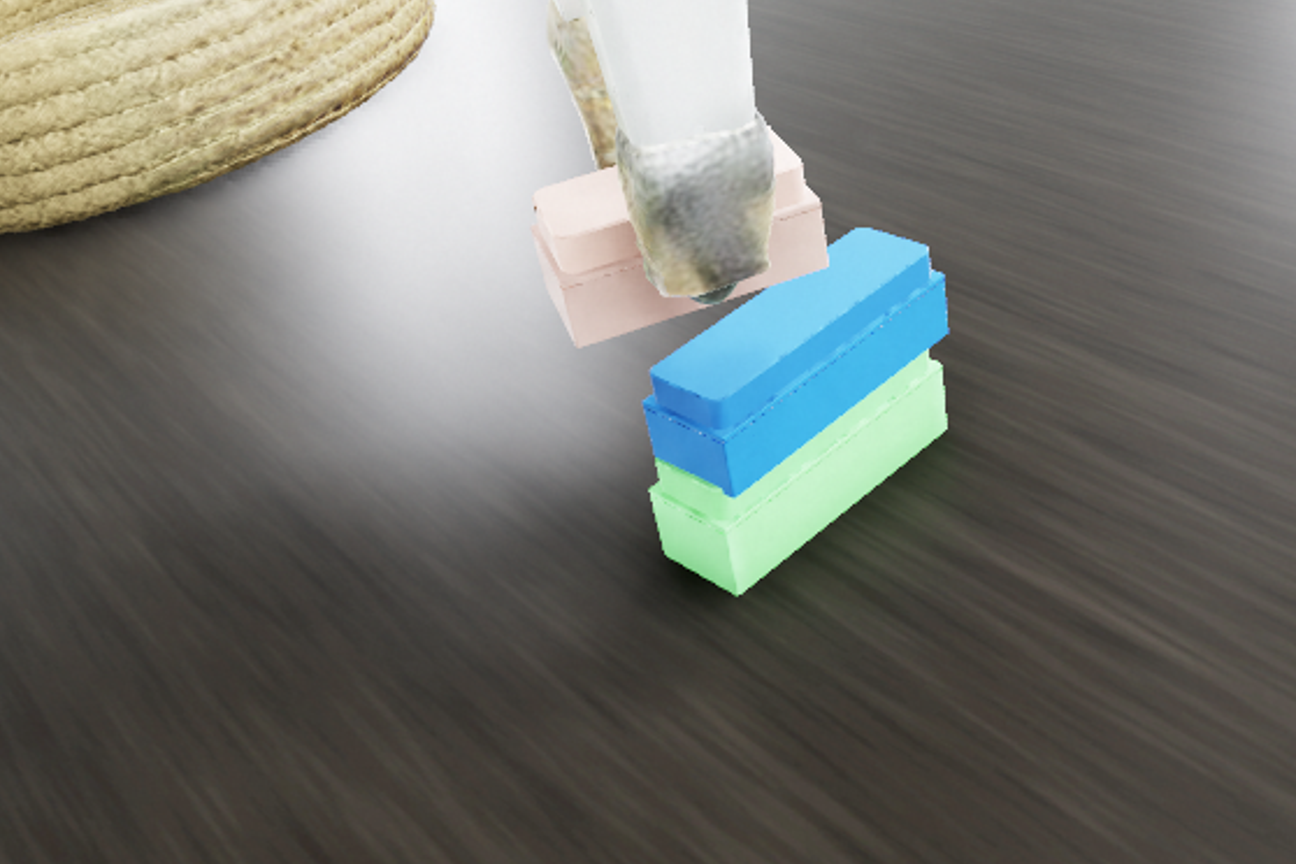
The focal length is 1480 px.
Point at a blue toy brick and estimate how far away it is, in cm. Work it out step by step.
Pixel: (797, 363)
Edges: (659, 459), (928, 251)
Size in pixels = √((928 − 659)² + (459 − 251)²) = 340 px
Actual size ≈ 5.8 cm
Distance from the camera = focal length × actual size / size in pixels = 1480 × 5.8 / 340 = 25.2 cm
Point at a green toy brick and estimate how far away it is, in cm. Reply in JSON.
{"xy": [865, 456], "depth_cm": 25.9}
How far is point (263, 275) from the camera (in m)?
0.373
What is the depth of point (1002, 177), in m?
0.349
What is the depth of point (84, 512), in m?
0.301
